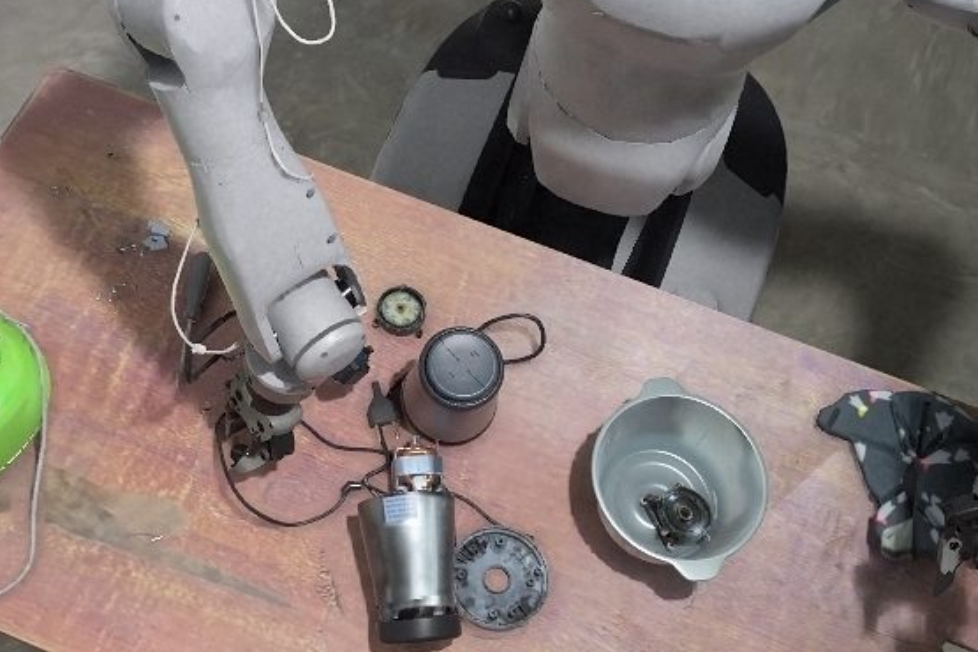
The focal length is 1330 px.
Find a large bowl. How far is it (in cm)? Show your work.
Position in the image: (721, 464)
Endpoints: (597, 436), (759, 527)
Span in the image = sqrt((759 - 597)**2 + (527 - 436)**2) = 186 px
True span ~ 17.9 cm
Depth = focal length * true span / span in the image = 1330 * 17.9 / 186 = 128.0 cm
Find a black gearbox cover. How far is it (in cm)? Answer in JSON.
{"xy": [700, 527], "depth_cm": 138.4}
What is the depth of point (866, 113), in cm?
253.6
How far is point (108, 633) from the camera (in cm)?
130.3
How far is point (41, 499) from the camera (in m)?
1.36
